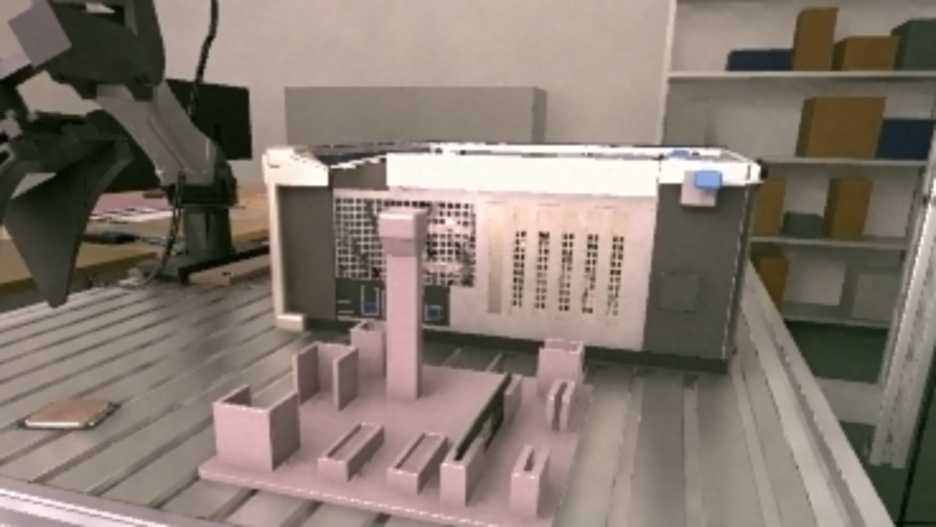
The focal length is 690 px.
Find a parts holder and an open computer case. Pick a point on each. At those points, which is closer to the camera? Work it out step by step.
Parts holder: at (385, 454), depth ≈ 42.6 cm
Open computer case: at (624, 217), depth ≈ 55.8 cm
Comparison: 42.6 < 55.8
Closer: parts holder
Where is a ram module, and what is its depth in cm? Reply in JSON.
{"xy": [494, 413], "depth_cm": 44.1}
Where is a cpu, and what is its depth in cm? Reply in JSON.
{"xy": [100, 413], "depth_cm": 48.3}
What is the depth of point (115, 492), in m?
0.388
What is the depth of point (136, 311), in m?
0.754
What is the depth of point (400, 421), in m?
0.474
